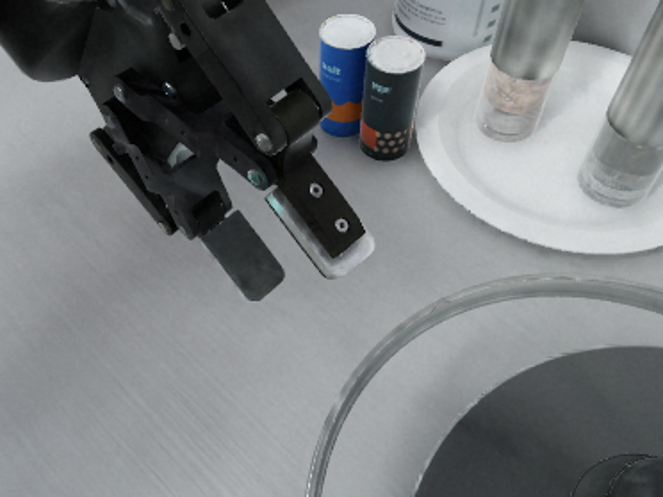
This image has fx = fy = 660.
[request] Of the silver grinder located at (617, 180) and the surface at (127, 439), which has the smaller depth? Answer in a sentence.
[reply] The silver grinder located at (617, 180) and the surface at (127, 439) differ in depth, and the closer of them is the surface at (127, 439).
[request] the depth at the dark small shaker located at (378, 109)? Report lengths in centimetres. Answer in a sentence.
[reply] In this image, the depth of the dark small shaker located at (378, 109) is roughly 48.3 centimeters.
[request] Would the surface at (152, 414) be more than 80 centimeters from the camera in this shot?
[reply] no
[request] Of the surface at (32, 155) and the surface at (555, 11), which sits deeper in the scene? Answer in a sentence.
[reply] From the camera's viewpoint, the farther of the surface at (32, 155) and the surface at (555, 11) is the surface at (32, 155).
[request] Between the surface at (446, 59) and the surface at (204, 364), which is further from where the shot was taken? Answer in a sentence.
[reply] Comparing the surface at (446, 59) and the surface at (204, 364), the more distant object is the surface at (446, 59).
[request] Estimate the distance that separates the dark small shaker located at (378, 109) and the silver grinder located at (617, 180). Report lengths in centimetres. Answer in a sentence.
[reply] Taking depth into account, the dark small shaker located at (378, 109) and the silver grinder located at (617, 180) are 17.2 centimeters apart.
[request] Range to the surface at (314, 123)? Report lengths in centimetres. Answer in a sentence.
[reply] The camera sees the surface at (314, 123) at a depth of 19.6 centimeters.
